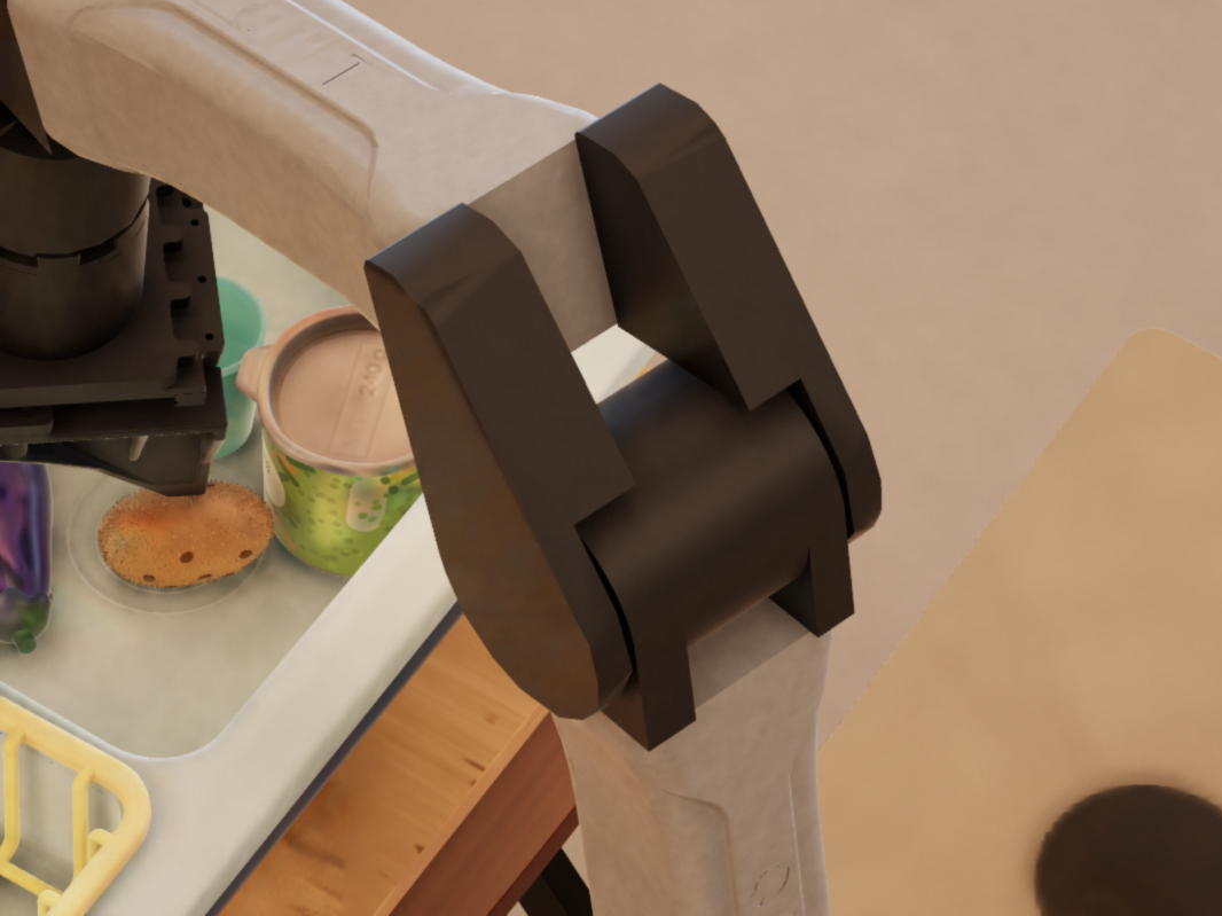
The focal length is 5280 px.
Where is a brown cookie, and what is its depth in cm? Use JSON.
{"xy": [178, 549], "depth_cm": 162.5}
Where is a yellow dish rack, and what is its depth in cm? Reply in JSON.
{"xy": [99, 767], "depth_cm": 154.7}
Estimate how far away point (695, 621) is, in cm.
125.9
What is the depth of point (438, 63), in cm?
129.4
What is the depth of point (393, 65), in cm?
129.2
